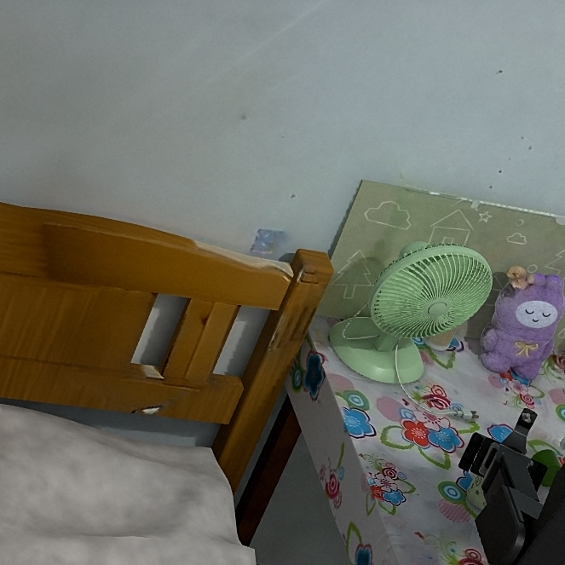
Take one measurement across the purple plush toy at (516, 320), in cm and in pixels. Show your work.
Physical span ≈ 12.3 cm
Opposite edges: (493, 314), (554, 332)
Span in pixels = √((554 - 493)² + (332 - 314)²) = 64 px
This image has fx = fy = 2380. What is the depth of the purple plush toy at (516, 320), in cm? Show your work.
Distance = focal length · physical span / span in pixels = 2380 · 12.3 / 64 = 457.4 cm
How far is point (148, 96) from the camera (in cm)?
412.5
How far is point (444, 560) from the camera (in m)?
4.054
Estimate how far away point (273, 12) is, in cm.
408.9
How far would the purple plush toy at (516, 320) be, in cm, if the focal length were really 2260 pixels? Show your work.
Distance = focal length · physical span / span in pixels = 2260 · 12.3 / 64 = 434.3 cm
